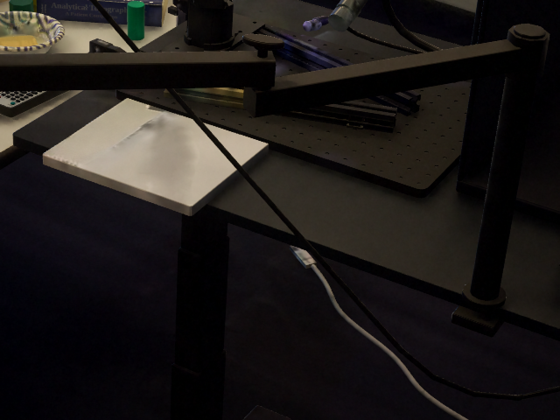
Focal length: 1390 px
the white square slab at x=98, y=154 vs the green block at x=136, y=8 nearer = The white square slab.
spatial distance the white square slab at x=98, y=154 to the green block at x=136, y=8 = 0.68m.
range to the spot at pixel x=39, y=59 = 1.17m.
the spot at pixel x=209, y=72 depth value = 1.20m.
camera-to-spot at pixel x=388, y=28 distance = 2.09m.
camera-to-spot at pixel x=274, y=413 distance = 2.57m.
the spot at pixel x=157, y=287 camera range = 3.04m.
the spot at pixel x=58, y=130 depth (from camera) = 1.76m.
